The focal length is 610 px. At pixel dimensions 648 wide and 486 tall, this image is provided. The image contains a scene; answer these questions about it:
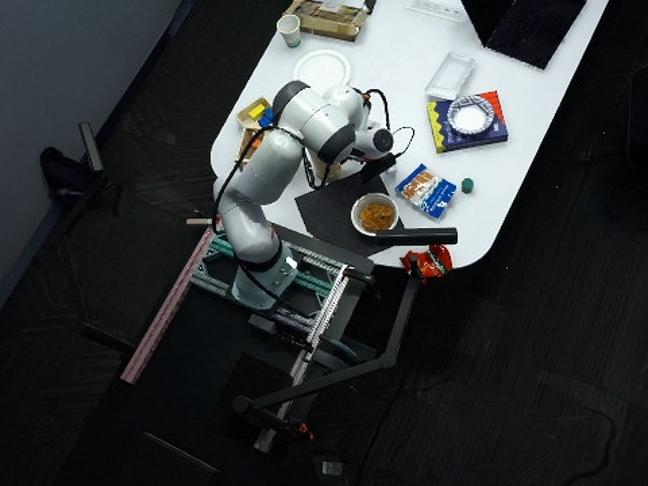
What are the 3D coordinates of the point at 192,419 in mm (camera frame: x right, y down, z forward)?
(-383, 512, 1775)

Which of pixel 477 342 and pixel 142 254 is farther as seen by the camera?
pixel 142 254

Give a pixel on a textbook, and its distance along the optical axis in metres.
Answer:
(500,132), 2.055 metres

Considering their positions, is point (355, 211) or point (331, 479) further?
point (331, 479)

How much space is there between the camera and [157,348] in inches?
73.97

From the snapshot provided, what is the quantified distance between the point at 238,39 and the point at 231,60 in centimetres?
14.1

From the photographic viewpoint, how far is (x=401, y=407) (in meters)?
2.52

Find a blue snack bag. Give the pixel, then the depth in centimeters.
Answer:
(440, 191), 201.2 centimeters

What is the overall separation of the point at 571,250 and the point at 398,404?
3.296 ft

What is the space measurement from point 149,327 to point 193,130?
1.58 metres

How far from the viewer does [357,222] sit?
6.595ft

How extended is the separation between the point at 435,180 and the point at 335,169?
1.105 feet

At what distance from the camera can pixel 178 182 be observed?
311.9 cm

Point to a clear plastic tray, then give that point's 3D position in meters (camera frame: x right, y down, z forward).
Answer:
(455, 76), at (0.473, -0.599, 2.194)

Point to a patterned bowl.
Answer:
(477, 112)

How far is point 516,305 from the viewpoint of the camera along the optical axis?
260.4cm

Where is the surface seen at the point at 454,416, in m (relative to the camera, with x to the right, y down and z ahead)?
(0.527, 0.701, 2.471)

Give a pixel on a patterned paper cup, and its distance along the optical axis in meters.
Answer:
[292, 34], 2.296 meters

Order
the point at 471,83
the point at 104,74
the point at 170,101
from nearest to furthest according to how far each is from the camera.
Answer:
the point at 471,83, the point at 104,74, the point at 170,101

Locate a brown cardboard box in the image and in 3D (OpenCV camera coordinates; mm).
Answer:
(334, 22), at (38, -832, 2302)

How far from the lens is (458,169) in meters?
2.07

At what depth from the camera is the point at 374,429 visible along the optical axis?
249.9 centimetres

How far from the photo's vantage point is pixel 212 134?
3.20 meters
